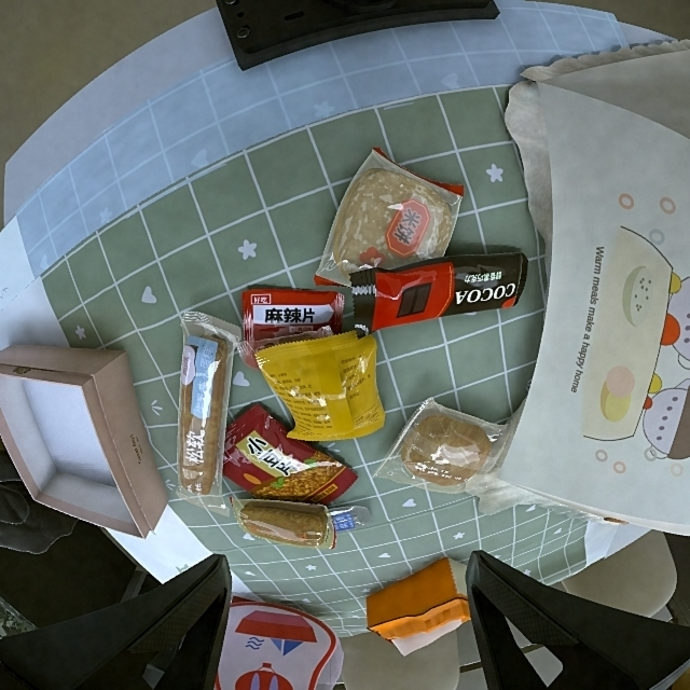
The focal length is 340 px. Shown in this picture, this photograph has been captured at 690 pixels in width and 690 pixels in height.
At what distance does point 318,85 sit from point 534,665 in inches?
57.95

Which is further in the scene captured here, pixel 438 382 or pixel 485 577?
pixel 438 382

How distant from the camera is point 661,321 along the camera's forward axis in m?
0.15

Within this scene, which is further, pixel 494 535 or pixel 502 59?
pixel 494 535

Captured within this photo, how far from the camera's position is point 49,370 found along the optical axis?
21.7 cm

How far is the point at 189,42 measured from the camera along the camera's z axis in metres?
0.17

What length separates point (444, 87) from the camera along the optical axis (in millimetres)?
193

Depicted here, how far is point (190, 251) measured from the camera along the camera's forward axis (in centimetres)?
23.8

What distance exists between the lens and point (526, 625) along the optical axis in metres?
0.05

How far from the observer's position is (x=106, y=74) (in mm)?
175

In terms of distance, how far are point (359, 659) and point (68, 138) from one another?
1409 millimetres

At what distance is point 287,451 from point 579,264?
0.932 ft

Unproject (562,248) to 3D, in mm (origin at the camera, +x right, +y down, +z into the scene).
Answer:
(159, -71, 204)

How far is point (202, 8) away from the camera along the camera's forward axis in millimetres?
643

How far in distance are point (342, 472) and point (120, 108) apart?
15.33 inches

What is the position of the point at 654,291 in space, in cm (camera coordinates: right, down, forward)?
(20.3, -3.5, 15.2)
